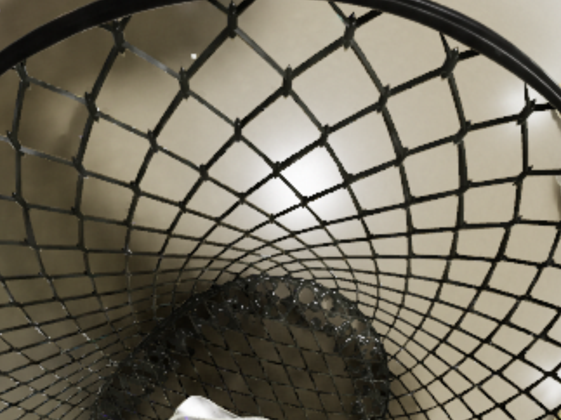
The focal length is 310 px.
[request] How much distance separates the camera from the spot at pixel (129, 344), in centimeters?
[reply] 11.2 centimetres
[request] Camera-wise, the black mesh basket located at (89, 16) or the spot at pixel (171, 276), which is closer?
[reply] The black mesh basket located at (89, 16)
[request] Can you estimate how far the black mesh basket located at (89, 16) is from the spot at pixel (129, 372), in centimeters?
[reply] 13.4 centimetres
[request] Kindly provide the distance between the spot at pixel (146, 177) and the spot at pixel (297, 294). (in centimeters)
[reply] 8.3 centimetres
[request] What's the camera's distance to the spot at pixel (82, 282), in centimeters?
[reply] 11.5 centimetres
